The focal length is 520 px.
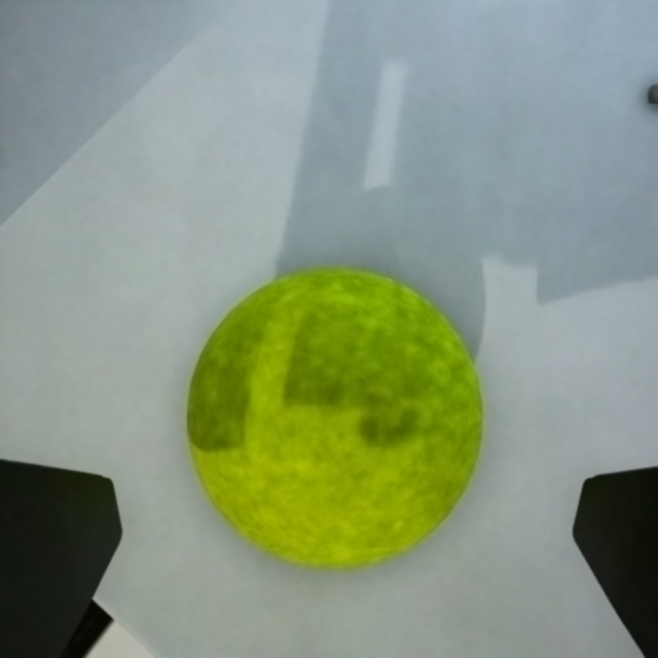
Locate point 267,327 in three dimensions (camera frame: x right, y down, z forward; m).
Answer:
(-0.011, 0.000, 0.095)

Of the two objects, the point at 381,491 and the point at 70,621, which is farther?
the point at 381,491

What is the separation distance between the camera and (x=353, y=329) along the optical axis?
3.61 inches

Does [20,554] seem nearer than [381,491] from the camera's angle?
Yes

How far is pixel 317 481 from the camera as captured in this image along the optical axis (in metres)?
0.086

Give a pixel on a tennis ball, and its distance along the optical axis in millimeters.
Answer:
[308, 394], 87 millimeters

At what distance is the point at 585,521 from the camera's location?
0.259ft

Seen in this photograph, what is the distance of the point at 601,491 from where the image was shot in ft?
0.243

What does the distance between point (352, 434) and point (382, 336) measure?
18 millimetres

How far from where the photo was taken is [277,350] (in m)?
0.091

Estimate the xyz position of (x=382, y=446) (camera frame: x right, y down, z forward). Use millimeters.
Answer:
(9, 20, 86)

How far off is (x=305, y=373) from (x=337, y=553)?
0.113 feet

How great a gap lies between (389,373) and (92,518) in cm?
5.0

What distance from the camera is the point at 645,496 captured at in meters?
0.064

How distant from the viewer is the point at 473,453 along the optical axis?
0.101 m

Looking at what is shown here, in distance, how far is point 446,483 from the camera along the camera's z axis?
9.5 centimetres
